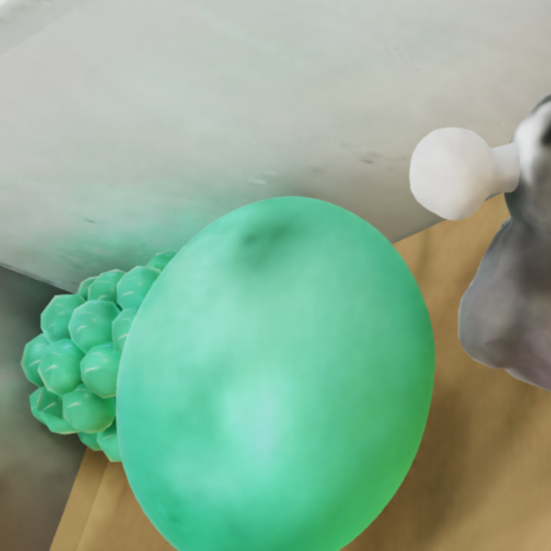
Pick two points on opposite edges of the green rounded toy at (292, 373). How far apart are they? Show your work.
Real span ≈ 5.4 cm
Endpoints: (117, 373), (433, 373)
Span in the image = 433 - 117 = 316 px
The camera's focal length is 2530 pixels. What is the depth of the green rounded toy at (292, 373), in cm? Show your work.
Depth = focal length · real span / span in the image = 2530 · 5.4 / 316 = 43.2 cm
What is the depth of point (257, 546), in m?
0.43
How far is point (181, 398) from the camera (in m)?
0.42
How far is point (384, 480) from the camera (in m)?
0.44
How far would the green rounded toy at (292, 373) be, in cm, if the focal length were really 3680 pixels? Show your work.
Depth = focal length · real span / span in the image = 3680 · 5.4 / 316 = 62.9 cm
